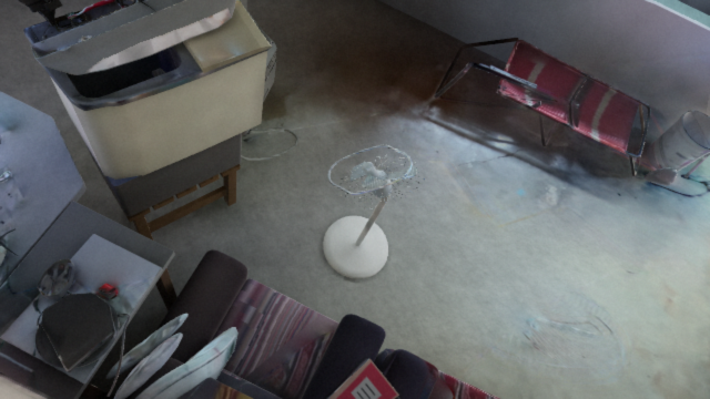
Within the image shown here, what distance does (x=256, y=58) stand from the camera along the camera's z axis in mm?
1872

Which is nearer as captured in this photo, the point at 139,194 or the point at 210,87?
the point at 210,87

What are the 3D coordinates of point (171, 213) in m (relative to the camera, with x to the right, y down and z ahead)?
(-0.921, 0.070, 2.561)

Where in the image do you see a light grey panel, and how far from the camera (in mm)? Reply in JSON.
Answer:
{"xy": [133, 27], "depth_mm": 1618}

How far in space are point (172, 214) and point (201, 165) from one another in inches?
16.47

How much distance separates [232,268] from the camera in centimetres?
215.9

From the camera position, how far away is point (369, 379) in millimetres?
2057

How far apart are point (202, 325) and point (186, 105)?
2.827 feet

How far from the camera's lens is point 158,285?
2.094m

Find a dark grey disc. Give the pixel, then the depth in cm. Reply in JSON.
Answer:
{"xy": [47, 356], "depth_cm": 158.0}

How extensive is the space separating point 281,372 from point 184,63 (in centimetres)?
128.4

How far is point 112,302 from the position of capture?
68.04 inches

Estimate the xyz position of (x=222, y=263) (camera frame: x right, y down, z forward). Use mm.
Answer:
(-560, 270, 2159)

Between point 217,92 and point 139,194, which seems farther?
point 139,194

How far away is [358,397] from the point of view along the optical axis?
6.649ft

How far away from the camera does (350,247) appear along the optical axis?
284.3cm

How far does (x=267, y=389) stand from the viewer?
2.105 m

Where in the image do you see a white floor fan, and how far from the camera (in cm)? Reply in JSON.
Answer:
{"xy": [365, 254], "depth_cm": 285.0}

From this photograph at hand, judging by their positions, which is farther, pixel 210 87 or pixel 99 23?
pixel 210 87

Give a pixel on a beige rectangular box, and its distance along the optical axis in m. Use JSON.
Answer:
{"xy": [205, 50], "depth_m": 1.743}

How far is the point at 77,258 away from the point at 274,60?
66.24 inches
